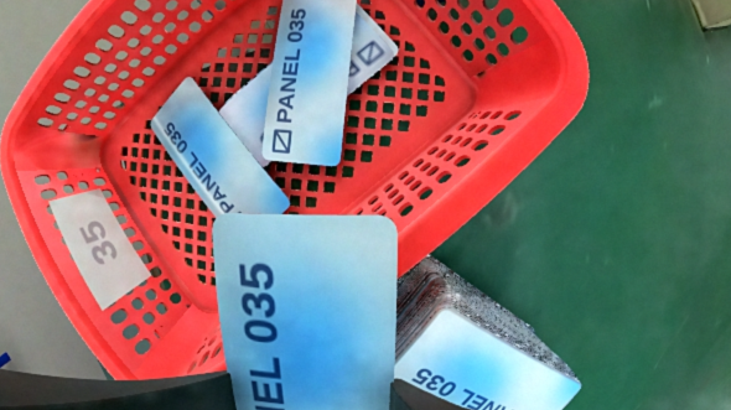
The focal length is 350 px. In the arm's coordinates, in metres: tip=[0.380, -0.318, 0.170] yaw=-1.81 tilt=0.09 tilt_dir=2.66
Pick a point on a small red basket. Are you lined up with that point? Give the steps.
Small red basket: at (518, 81)
Where the gripper would land: (340, 279)
Offset right in the picture: about 0.072 m
Offset up in the picture: about 0.088 m
Picture right, in the arm's axes = (cos(yaw), sin(yaw)) = (cos(-1.81), sin(-1.81)) = (-0.237, -0.972)
Picture up, in the arm's axes = (-sin(yaw), cos(yaw)) = (0.972, -0.237)
Move = offset right * picture right + offset up * picture up = 0.072 * (-0.237, -0.972) + 0.088 * (0.972, -0.237) = (0.068, -0.091) m
Goal = tip + move = (0.380, -0.318) + (0.068, -0.091) = (0.448, -0.409) m
Length of the move = sqrt(0.068^2 + (-0.091)^2) = 0.114 m
Lined up (within 0.02 m)? 0.114 >= 0.02, so no
